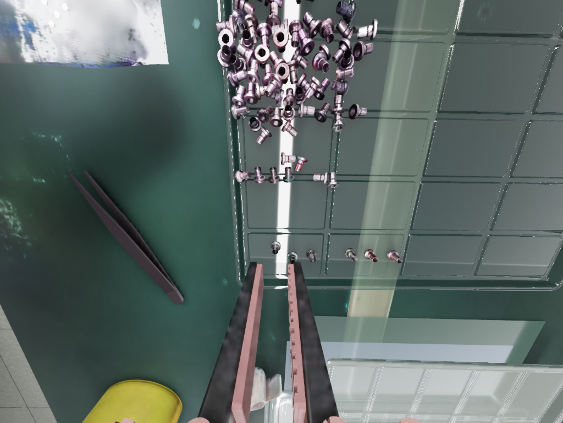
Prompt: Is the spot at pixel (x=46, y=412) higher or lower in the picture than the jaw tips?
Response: lower

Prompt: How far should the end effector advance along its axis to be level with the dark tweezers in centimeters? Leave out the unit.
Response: 4.0

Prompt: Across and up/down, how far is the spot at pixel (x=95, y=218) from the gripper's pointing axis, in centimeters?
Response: left 15.6, up 1.1

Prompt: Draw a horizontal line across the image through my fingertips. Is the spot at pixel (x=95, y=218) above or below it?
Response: above

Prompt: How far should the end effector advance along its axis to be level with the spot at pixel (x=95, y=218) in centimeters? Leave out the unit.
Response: 5.4

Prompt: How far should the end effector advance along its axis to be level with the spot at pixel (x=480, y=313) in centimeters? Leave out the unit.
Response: 3.7

